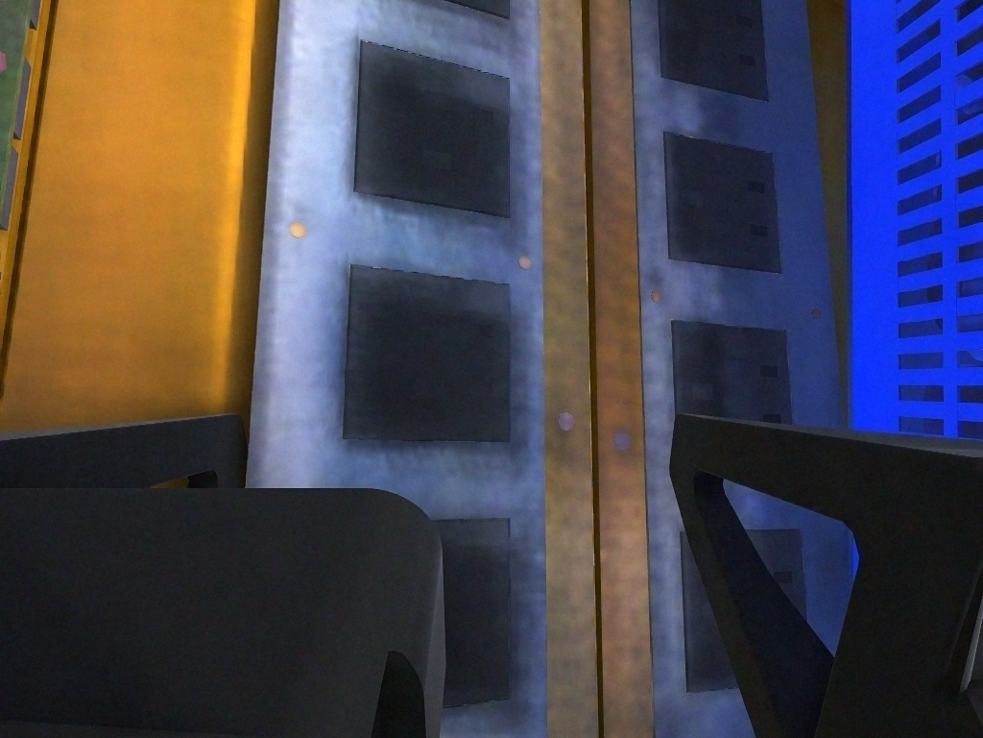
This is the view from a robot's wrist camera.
> What three-part shift, in the hand's frame, reaches the spot at (855, 337)?
10.3 cm right, 1.3 cm up and 3.5 cm forward
> What distance lies between the spot at (807, 120) and the tips of the gripper?
16.0 cm
> how do i move the hand so it points straight at the spot at (539, 29), left/right and up/down
2.0 cm right and 9.0 cm up
> How far from the camera would you say the spot at (539, 29) is?
16.7 cm
